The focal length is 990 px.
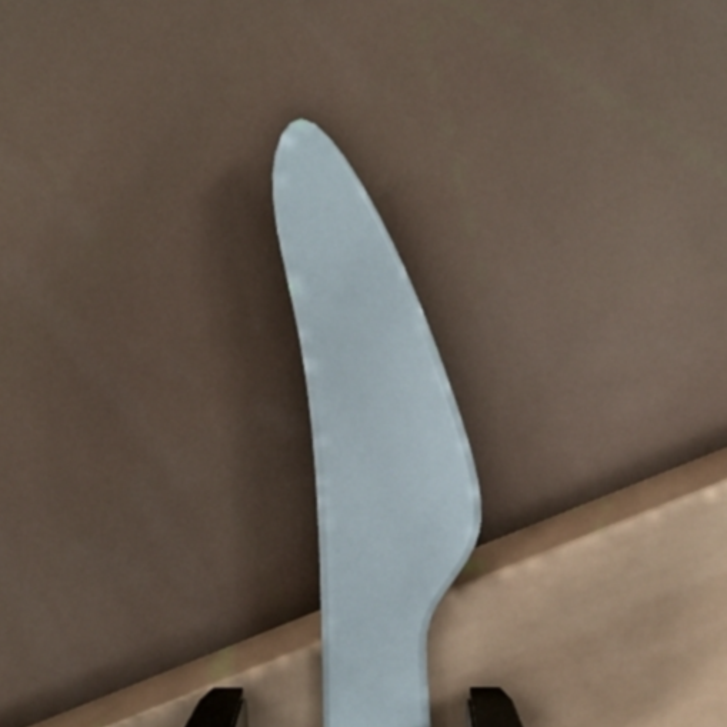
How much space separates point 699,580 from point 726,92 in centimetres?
8.4

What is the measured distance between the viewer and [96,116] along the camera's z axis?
17.2 centimetres

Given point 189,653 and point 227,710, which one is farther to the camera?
point 189,653

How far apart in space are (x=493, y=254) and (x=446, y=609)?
0.204 feet

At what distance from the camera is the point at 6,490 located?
7.26 inches

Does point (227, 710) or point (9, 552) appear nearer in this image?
point (227, 710)

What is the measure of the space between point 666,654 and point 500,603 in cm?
3.0

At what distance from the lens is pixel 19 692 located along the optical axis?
7.54 inches

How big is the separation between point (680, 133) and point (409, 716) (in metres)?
0.11

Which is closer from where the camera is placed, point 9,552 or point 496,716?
point 496,716

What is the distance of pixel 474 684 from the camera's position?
17.3 centimetres

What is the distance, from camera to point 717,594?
0.553 feet

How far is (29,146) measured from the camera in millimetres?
173

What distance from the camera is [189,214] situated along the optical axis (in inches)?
6.88

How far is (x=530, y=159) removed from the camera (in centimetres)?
17.1

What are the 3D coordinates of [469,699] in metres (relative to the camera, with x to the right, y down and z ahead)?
(0.018, 0.057, 0.169)

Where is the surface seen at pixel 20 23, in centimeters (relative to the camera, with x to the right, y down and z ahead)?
(-5.9, -5.8, 17.0)

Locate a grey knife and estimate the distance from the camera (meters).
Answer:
(400,574), 0.166 meters
